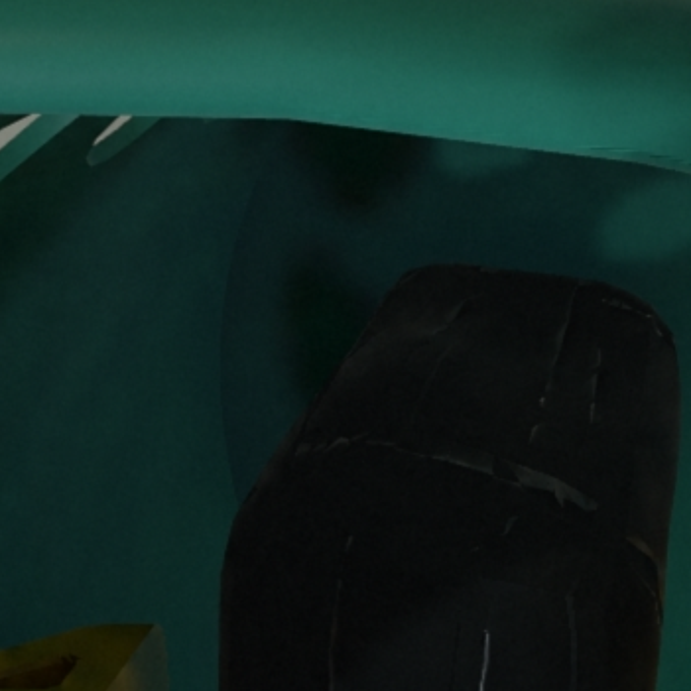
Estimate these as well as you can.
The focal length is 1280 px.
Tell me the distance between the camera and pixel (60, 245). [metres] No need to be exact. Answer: Seen from the camera, pixel (60, 245) lies at a depth of 0.11 metres.
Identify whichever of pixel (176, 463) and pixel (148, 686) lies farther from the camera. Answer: Given pixel (176, 463) and pixel (148, 686), the farther one from the lens is pixel (176, 463).
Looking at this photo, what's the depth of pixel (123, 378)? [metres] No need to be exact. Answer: The photo places pixel (123, 378) at a depth of 0.13 metres.
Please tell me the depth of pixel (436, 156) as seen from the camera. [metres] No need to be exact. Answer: From the viewpoint of this photo, pixel (436, 156) is 0.14 metres away.
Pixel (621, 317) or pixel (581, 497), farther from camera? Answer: Depth comparison of pixel (621, 317) and pixel (581, 497): the farther is pixel (621, 317).
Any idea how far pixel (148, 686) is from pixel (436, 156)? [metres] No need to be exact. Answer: The direct distance between pixel (148, 686) and pixel (436, 156) works out to 0.06 metres.
